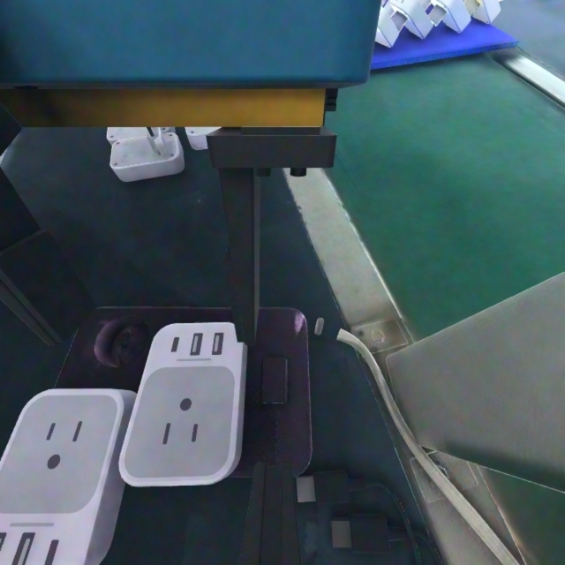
estimated depth of the black cable near (340, 485) = 16 cm.
depth of the white adapter near (208, 410) = 13 cm.
pixel (489, 530) camera depth = 15 cm.
